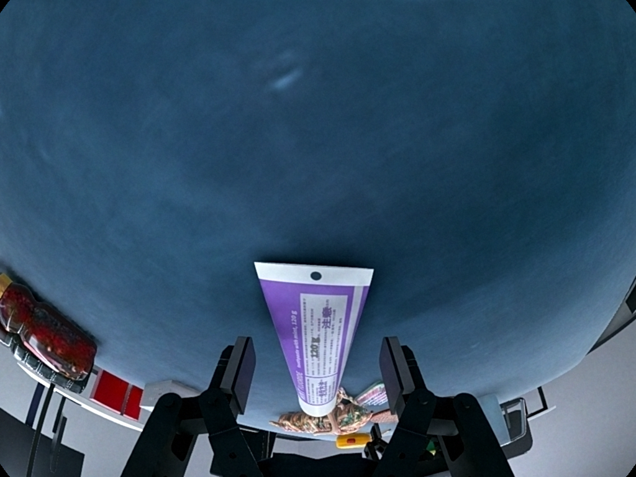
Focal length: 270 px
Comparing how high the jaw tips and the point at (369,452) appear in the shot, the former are higher.
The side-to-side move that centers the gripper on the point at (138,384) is 288 millimetres left.
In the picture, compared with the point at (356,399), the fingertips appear higher.
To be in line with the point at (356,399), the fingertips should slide 44 millimetres right.
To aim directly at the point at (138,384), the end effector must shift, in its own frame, down.
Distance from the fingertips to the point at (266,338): 50 millimetres.
